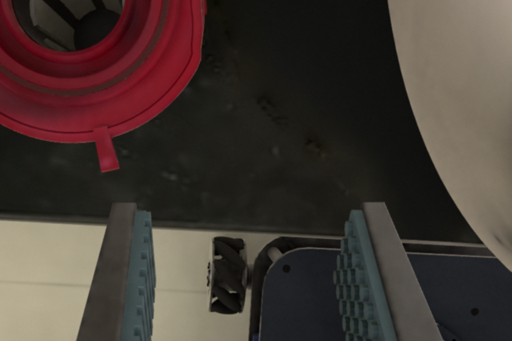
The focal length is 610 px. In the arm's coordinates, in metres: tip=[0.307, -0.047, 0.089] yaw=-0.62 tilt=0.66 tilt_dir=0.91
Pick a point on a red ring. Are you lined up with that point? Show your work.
Red ring: at (131, 14)
Going straight down, the gripper lands at: (210, 187)
Offset right in the picture: about -0.029 m
Offset up in the picture: about 0.063 m
Picture right, in the arm's axes = (cos(yaw), sin(yaw)) = (cos(-0.62), sin(-0.62)) = (0.814, -0.581)
Picture up, in the arm's axes = (-sin(yaw), cos(yaw)) = (0.581, 0.814)
Move = offset right * picture right + offset up * picture up = -0.029 * (0.814, -0.581) + 0.063 * (0.581, 0.814) = (0.013, 0.068) m
New position = tip + move = (0.307, -0.047) + (0.013, 0.068) = (0.320, 0.021) m
Length of the move = sqrt(0.013^2 + 0.068^2) = 0.069 m
Lined up (within 0.02 m)? 0.069 >= 0.02, so no
